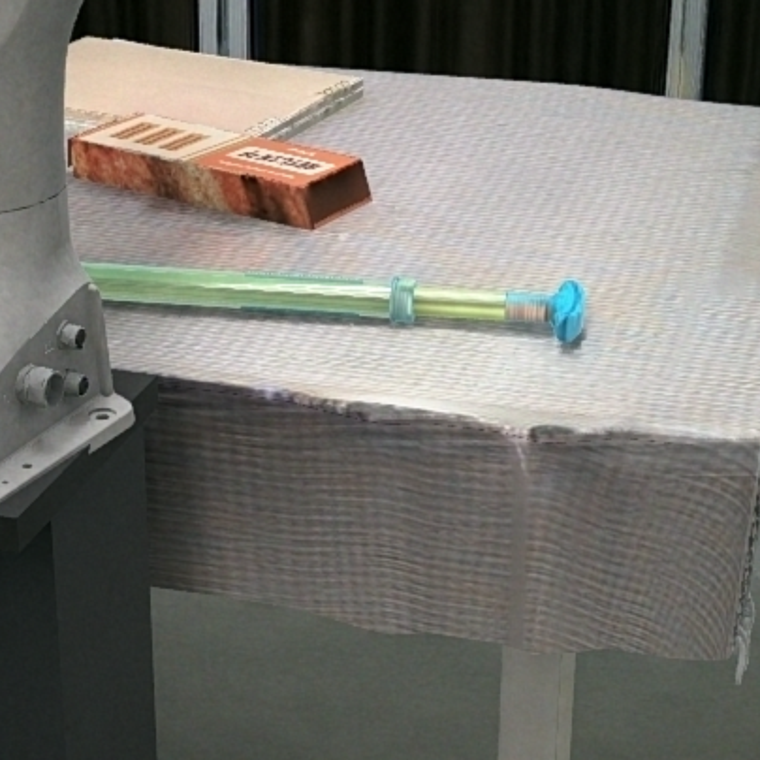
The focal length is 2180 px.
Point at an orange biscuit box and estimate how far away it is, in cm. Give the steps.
Pixel: (226, 187)
Edges: (67, 138), (370, 201)
Span in the image = sqrt((370 - 67)^2 + (201 - 138)^2) = 309 px
Physical span: about 24.9 cm
Depth = focal length * physical span / span in the image = 2180 * 24.9 / 309 = 175.7 cm
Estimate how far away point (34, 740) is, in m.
1.337
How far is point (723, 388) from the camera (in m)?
1.396
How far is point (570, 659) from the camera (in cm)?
184.2
